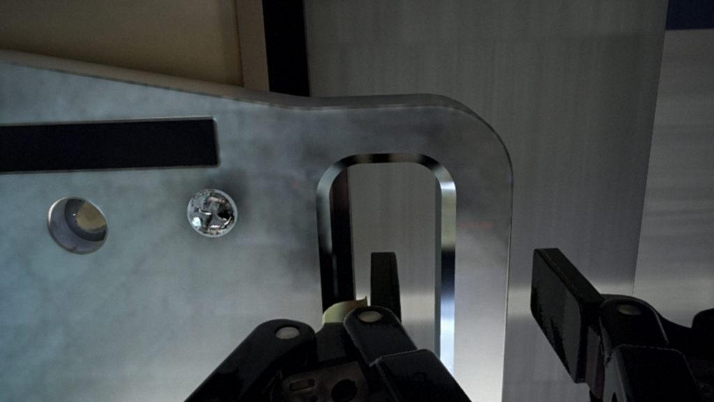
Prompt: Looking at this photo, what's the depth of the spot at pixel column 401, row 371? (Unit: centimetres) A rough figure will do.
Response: Maybe 10 cm.

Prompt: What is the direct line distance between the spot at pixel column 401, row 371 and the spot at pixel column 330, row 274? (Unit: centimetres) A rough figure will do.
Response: Approximately 6 cm.

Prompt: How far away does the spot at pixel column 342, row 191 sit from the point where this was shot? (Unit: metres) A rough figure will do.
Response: The camera is 0.16 m from the spot at pixel column 342, row 191.

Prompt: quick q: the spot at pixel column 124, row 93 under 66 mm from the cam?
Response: No.

